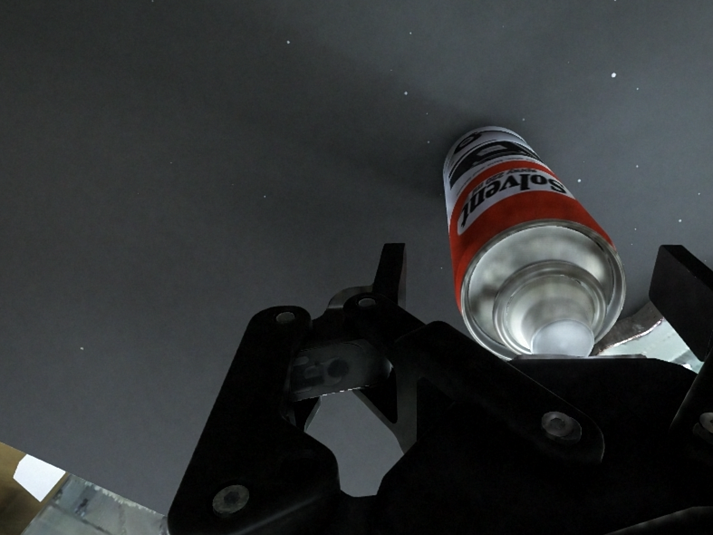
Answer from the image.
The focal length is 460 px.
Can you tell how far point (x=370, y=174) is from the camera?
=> The camera is 0.269 metres from point (x=370, y=174).
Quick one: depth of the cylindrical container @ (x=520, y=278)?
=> I'd estimate 0.121 metres.
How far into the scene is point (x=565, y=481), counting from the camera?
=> About 0.067 metres from the camera.
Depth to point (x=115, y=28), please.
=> Estimated at 0.255 metres.
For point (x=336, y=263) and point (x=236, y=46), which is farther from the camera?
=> Point (x=336, y=263), I'd say.
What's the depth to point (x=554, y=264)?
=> That's 0.118 metres.
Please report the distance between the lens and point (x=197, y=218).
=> It's 0.299 metres away.
